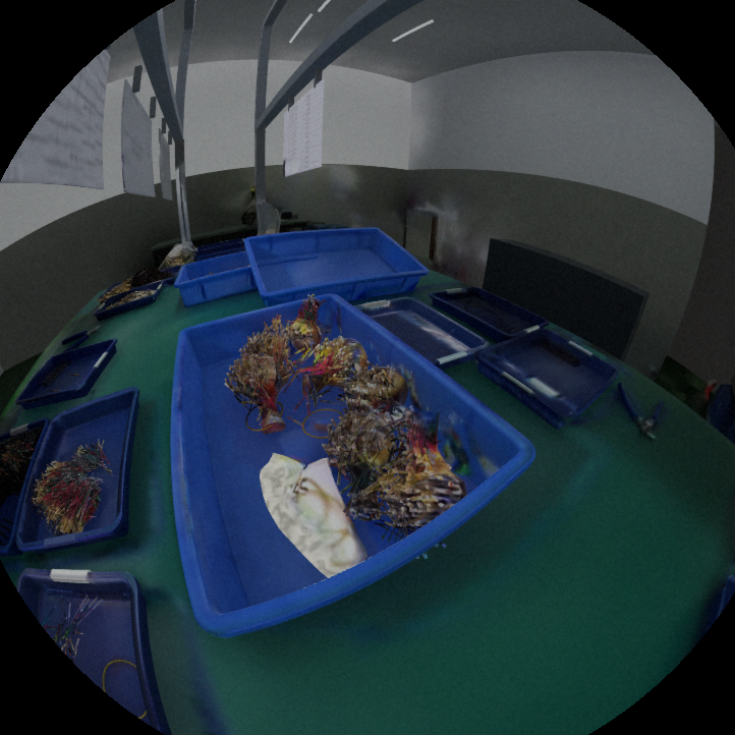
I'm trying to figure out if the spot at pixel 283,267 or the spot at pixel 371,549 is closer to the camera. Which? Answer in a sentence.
Out of the spot at pixel 283,267 and the spot at pixel 371,549, closest to the camera is the spot at pixel 371,549.
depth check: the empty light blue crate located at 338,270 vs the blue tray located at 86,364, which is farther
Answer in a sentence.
Comparing how far the empty light blue crate located at 338,270 and the blue tray located at 86,364 are from the camera, the farther is the empty light blue crate.
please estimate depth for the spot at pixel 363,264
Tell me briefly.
The spot at pixel 363,264 sits 71.1cm from the camera.
